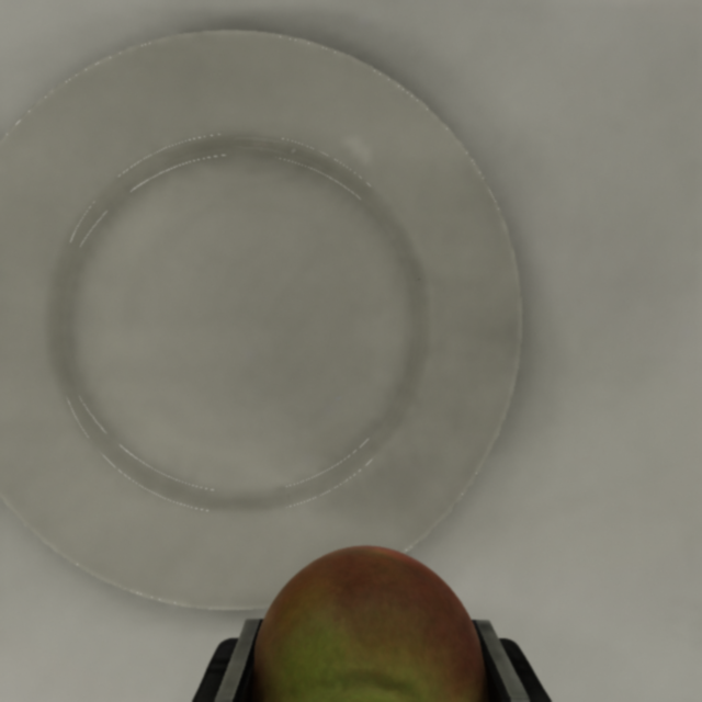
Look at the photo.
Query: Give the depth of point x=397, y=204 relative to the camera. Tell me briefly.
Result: Looking through the camera, point x=397, y=204 is about 21.6cm away.
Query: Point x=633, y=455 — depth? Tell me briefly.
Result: Along the camera's viewing axis, point x=633, y=455 is 24.4cm out.
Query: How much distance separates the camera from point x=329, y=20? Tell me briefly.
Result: Looking through the camera, point x=329, y=20 is about 23.2cm away.
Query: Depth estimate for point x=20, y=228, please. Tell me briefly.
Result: The depth of point x=20, y=228 is 20.5cm.
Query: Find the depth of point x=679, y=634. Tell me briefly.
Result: Point x=679, y=634 lies at roughly 24.7cm from the camera.
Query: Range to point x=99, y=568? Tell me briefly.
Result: The range from the camera to point x=99, y=568 is 20.5cm.
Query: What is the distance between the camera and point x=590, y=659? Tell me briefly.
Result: The camera sees point x=590, y=659 at a depth of 24.6cm.
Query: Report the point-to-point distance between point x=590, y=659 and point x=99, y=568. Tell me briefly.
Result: Point x=590, y=659 and point x=99, y=568 are 25.0cm apart.
